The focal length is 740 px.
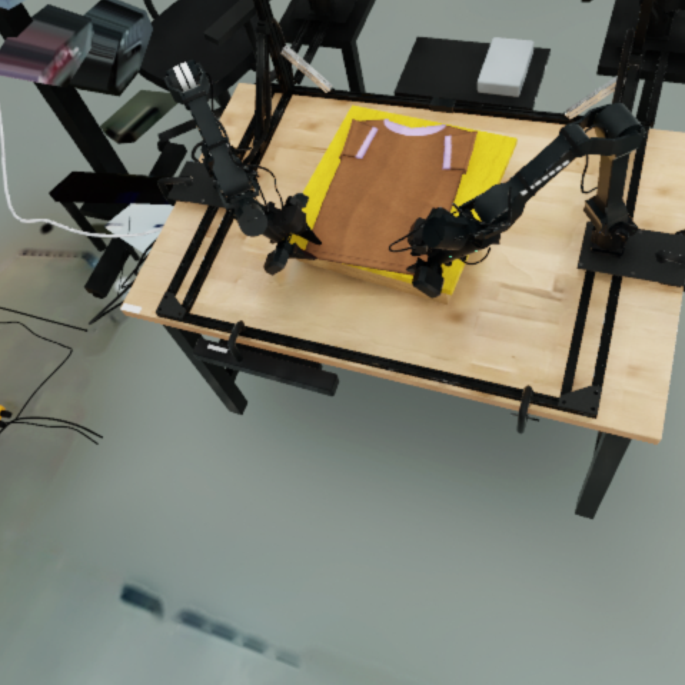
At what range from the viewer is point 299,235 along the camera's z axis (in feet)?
5.274

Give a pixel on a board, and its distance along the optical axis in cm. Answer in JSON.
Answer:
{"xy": [316, 180], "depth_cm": 172.9}

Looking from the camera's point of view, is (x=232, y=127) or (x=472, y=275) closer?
(x=472, y=275)

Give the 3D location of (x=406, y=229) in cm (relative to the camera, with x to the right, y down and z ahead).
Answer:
(14.1, -24.8, 161.6)

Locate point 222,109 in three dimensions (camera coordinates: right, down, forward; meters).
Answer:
(-0.484, -0.939, 2.914)

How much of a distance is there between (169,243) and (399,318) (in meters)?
0.634

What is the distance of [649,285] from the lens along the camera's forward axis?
158.1 cm

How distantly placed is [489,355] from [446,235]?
1.146 feet

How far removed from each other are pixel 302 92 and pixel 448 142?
0.514 metres

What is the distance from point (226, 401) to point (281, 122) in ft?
2.911

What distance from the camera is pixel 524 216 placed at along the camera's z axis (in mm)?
1712

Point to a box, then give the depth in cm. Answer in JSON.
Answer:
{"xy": [509, 75], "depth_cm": 188.2}

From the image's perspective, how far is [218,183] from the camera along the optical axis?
146.8cm

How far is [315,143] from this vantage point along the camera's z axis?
6.314 ft

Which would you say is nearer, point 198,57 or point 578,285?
point 578,285

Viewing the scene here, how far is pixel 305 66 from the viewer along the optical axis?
191.4 cm

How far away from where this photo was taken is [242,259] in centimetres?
178.9

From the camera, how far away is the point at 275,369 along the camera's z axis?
1.674 meters

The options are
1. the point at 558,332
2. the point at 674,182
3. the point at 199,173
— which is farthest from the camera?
the point at 199,173
